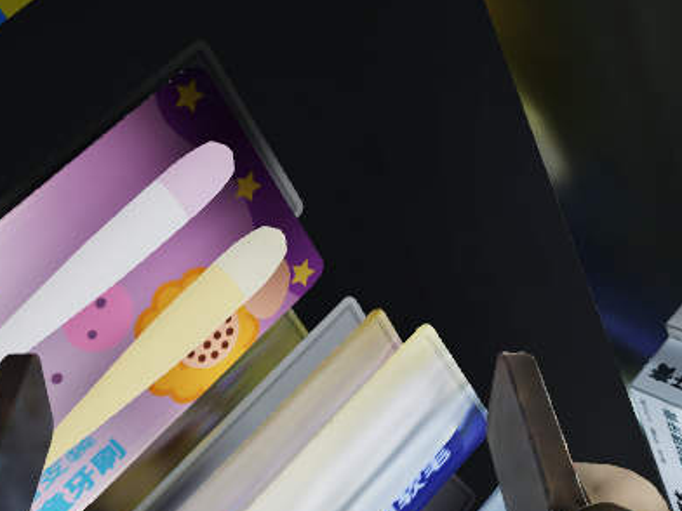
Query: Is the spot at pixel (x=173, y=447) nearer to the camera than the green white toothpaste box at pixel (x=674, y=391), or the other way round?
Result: the spot at pixel (x=173, y=447)
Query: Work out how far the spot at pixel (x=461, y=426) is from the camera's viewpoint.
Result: roughly 31 centimeters
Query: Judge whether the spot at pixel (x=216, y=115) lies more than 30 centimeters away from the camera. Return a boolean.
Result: false
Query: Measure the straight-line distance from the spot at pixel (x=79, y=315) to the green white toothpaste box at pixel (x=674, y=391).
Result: roughly 40 centimeters
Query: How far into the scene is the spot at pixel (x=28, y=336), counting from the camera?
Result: roughly 22 centimeters
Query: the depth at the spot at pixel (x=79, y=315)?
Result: roughly 23 centimeters
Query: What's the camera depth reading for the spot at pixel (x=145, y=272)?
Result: roughly 24 centimeters
